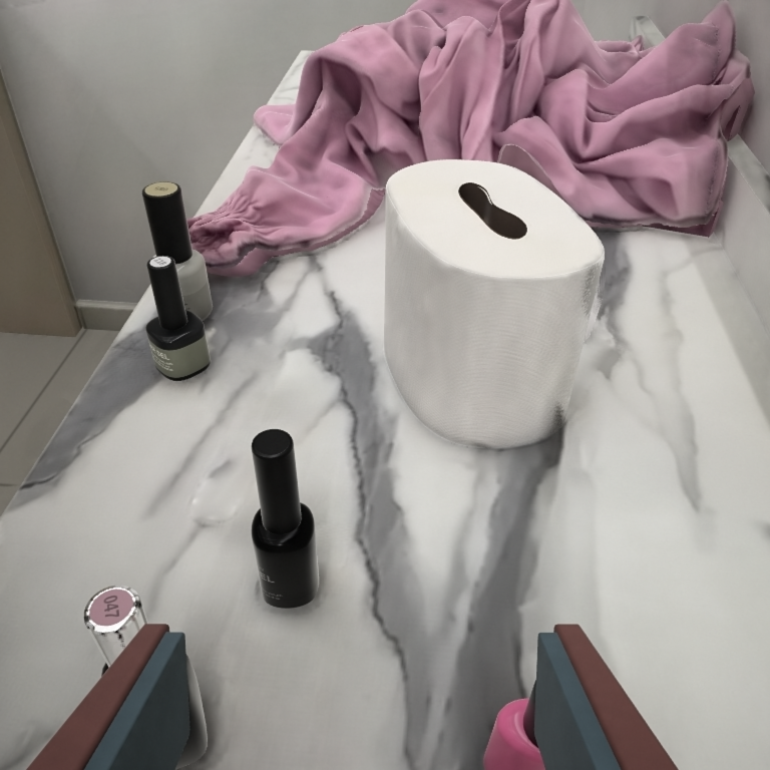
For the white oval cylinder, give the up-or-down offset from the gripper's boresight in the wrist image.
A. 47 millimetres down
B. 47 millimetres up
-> B. 47 millimetres up
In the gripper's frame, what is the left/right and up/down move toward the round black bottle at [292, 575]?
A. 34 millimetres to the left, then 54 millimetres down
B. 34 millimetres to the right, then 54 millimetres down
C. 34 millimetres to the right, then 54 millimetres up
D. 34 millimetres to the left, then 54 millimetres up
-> A. 34 millimetres to the left, then 54 millimetres down
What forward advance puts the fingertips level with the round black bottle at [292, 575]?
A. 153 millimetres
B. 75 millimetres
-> A. 153 millimetres
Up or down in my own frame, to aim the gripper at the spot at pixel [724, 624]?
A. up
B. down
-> B. down
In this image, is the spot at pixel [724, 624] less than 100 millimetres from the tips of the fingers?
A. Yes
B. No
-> B. No
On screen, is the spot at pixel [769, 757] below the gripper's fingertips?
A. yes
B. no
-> A. yes
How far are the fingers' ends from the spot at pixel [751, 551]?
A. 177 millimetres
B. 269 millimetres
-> B. 269 millimetres
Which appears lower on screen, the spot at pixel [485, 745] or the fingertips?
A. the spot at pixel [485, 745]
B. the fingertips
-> A. the spot at pixel [485, 745]
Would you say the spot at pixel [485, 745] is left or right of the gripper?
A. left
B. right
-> B. right
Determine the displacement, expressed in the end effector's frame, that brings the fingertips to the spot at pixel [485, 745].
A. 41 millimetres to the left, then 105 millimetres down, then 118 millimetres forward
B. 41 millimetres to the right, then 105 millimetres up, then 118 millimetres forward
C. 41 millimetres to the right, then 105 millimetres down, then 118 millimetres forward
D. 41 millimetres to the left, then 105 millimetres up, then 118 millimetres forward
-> C. 41 millimetres to the right, then 105 millimetres down, then 118 millimetres forward
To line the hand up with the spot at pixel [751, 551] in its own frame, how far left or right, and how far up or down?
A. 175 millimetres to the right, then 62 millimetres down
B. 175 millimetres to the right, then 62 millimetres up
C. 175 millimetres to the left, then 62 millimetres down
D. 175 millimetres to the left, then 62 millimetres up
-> A. 175 millimetres to the right, then 62 millimetres down
